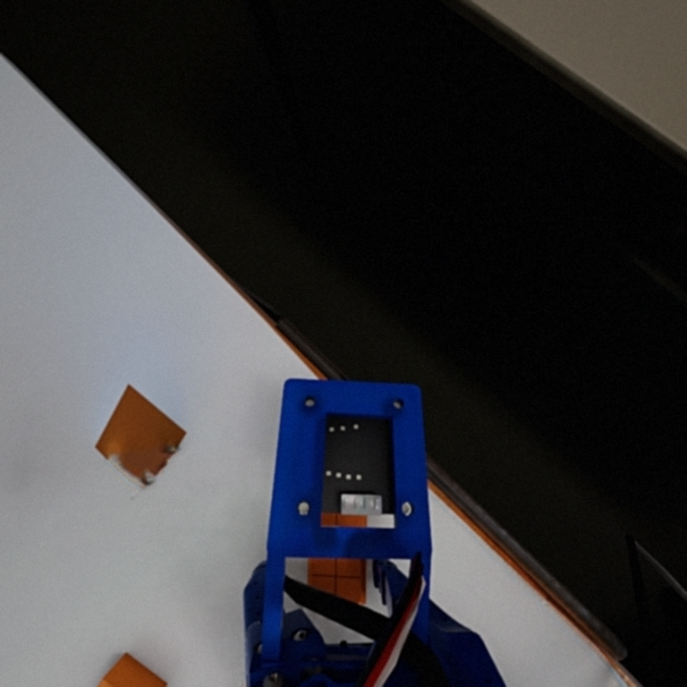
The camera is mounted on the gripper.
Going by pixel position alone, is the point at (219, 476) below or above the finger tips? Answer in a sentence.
The point at (219, 476) appears above the finger tips in the photo.
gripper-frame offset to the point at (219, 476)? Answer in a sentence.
The TCP reaches the point at (219, 476) after a tool-frame translation of 3.1 inches left, 1.0 inches up and 1.8 inches forward.
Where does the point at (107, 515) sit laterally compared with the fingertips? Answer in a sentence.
To be in line with the point at (107, 515), the fingertips should slide 5.9 inches left.
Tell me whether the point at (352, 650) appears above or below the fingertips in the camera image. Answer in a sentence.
In the camera image, the point at (352, 650) is below the fingertips.
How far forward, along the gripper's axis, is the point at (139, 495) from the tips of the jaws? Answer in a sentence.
Along the gripper's pointing direction, the point at (139, 495) lies ahead of the fingertips by 2.0 inches.
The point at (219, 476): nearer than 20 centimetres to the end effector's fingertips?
Yep
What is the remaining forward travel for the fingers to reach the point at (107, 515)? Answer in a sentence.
The along-axis distance from the fingertips to the point at (107, 515) works out to 2.0 inches.
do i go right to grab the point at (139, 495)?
Nope
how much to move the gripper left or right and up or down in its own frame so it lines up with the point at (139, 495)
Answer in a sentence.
Aligning the claw with the point at (139, 495) in the gripper frame takes 5.1 inches left and 0.5 inches up.
